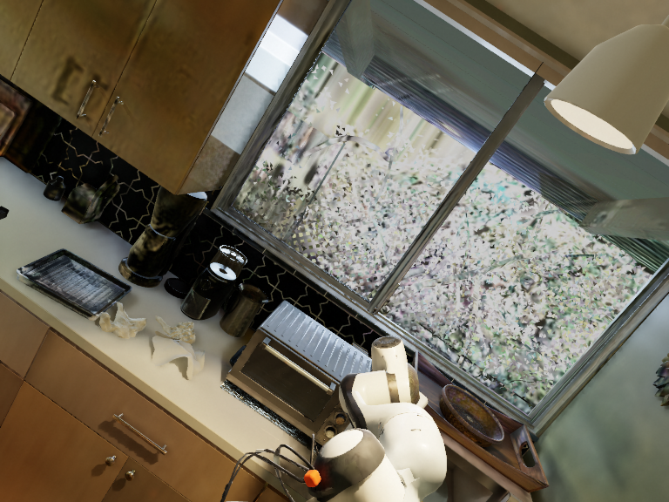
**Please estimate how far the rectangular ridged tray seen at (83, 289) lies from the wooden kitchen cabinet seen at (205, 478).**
73 cm

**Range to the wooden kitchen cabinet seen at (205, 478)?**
141 cm

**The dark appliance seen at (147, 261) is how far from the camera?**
177 cm

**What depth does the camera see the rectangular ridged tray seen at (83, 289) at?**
156 cm

